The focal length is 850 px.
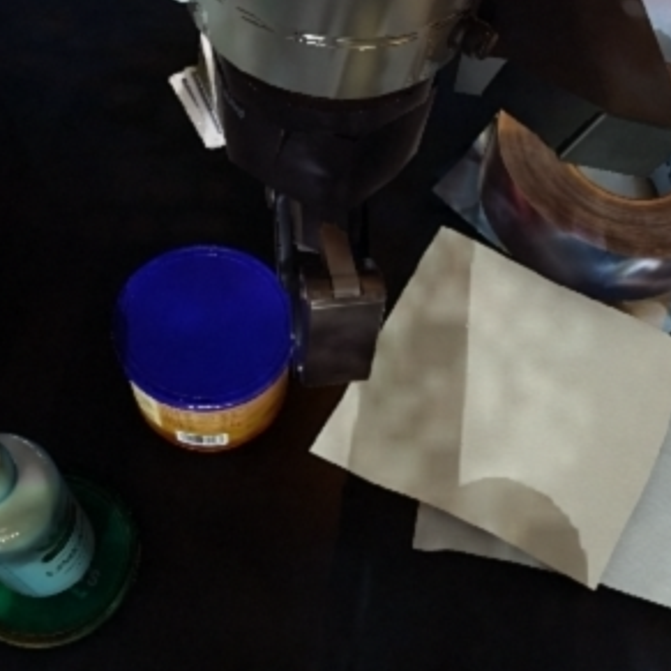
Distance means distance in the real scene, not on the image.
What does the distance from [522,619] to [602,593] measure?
0.04 metres

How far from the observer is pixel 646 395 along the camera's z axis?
0.48m

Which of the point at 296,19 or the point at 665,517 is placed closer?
the point at 296,19

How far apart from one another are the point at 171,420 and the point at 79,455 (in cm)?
6.1

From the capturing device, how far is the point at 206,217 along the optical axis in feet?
1.69

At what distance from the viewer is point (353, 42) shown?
22.3cm

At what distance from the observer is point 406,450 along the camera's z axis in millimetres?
452

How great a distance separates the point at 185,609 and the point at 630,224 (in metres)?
0.32

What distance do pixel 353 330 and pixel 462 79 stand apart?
9.1 centimetres

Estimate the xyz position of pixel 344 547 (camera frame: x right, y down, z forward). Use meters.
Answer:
(0.005, 0.109, 0.429)

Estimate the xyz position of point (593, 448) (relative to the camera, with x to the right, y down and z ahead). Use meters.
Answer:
(0.140, 0.062, 0.460)

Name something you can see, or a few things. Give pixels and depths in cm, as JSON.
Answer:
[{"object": "bottle", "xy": [35, 545], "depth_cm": 32.6}, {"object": "paper towel", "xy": [536, 390], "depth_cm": 47.5}]

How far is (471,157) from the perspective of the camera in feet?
1.81

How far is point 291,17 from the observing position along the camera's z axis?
0.22 m

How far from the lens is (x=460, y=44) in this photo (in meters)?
0.24

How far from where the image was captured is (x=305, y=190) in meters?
0.29
